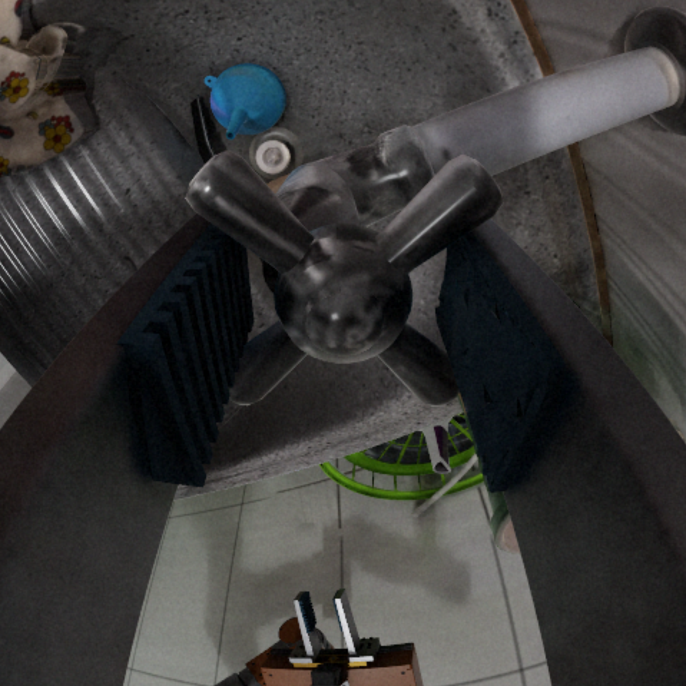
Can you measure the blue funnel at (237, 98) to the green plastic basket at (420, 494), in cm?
81.0 cm
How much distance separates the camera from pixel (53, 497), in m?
0.023 m
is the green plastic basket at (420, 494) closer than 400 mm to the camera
no
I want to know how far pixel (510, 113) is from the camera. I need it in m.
0.092 m
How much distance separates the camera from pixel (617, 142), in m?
0.156 m
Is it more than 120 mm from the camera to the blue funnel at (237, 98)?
yes
